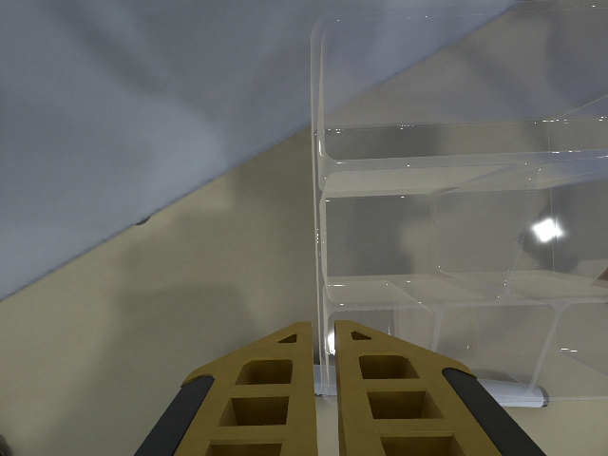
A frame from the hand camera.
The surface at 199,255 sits 15.3 cm from the camera.
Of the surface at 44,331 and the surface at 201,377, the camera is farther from the surface at 44,331.
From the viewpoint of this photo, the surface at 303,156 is 15.3 cm away.
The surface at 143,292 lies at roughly 15.3 cm from the camera.
